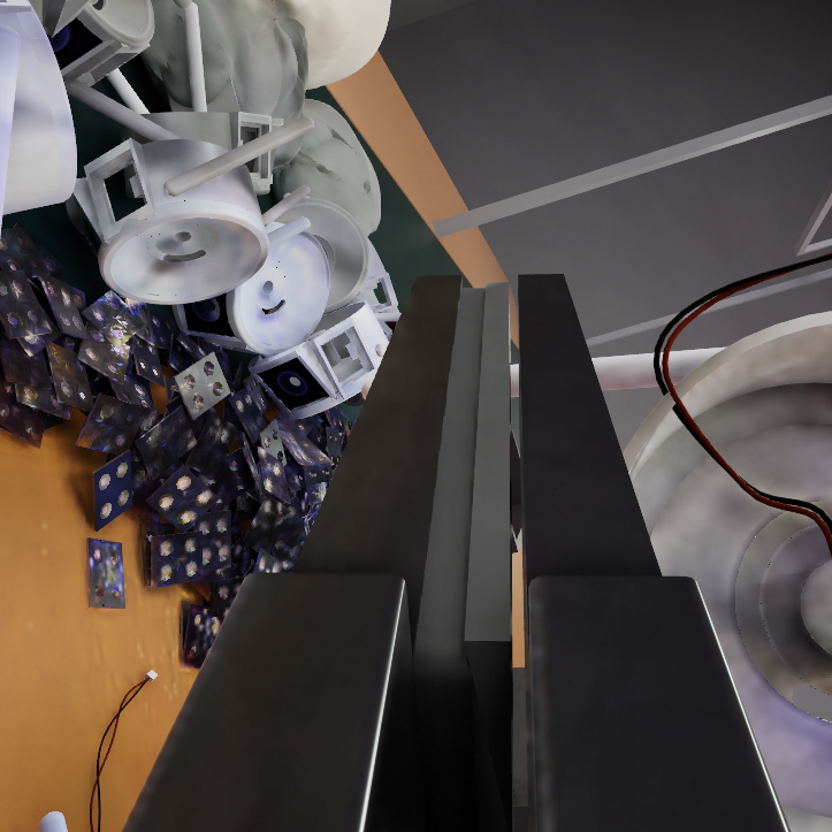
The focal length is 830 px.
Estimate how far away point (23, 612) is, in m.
0.373
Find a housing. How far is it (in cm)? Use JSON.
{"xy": [181, 184], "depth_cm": 45.1}
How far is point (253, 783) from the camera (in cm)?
2.6
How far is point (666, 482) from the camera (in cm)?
17.8
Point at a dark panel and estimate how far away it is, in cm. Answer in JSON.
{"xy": [2, 287], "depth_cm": 40.5}
